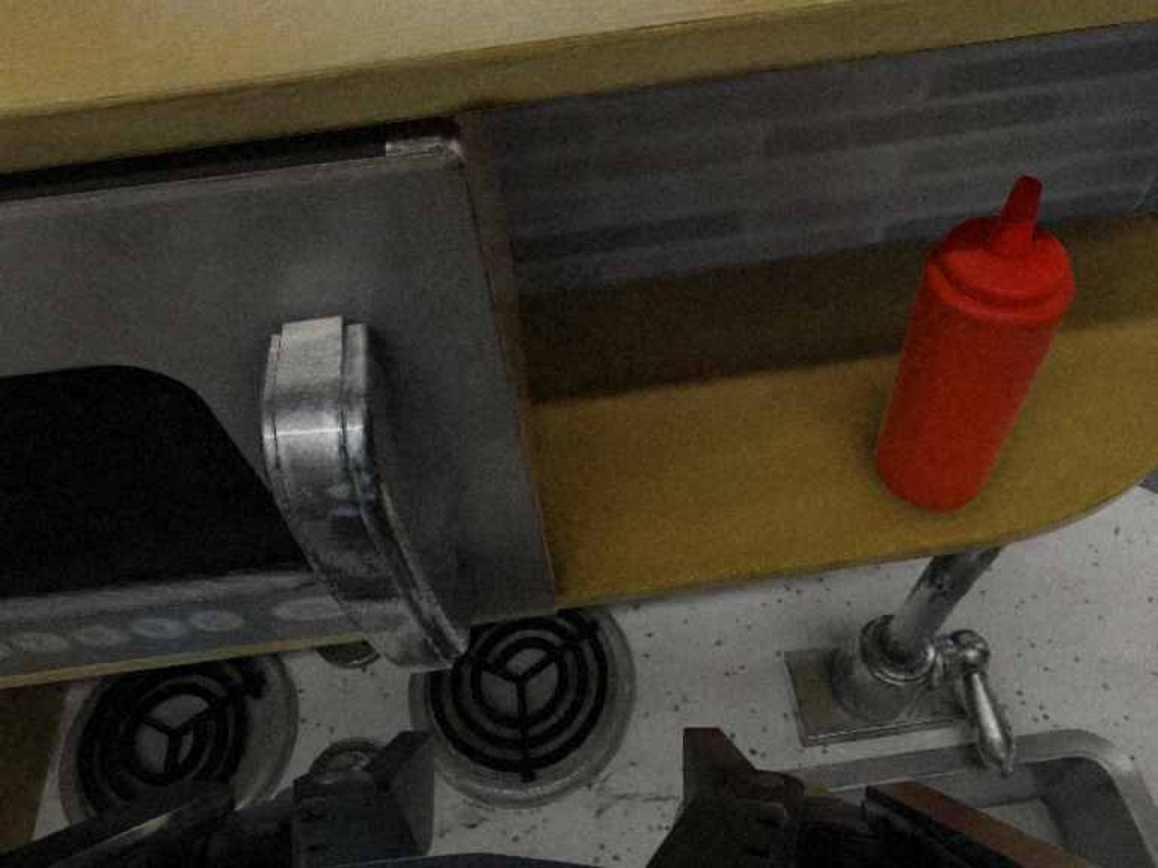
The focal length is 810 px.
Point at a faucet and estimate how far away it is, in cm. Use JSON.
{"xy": [926, 605], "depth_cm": 35.1}
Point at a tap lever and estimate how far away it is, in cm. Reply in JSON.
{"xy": [1000, 754], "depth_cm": 41.4}
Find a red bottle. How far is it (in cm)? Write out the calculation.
Position in the image: (994, 353)
Edges: (912, 312), (1037, 371)
Apparent span = sqrt((1037 - 912)^2 + (371 - 312)^2) = 138 px
Real span: about 3.5 cm
Distance from the camera = focal length * real span / apparent span = 810 * 3.5 / 138 = 20.5 cm
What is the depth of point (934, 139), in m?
0.294
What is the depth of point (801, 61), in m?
0.114
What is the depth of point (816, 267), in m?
0.325
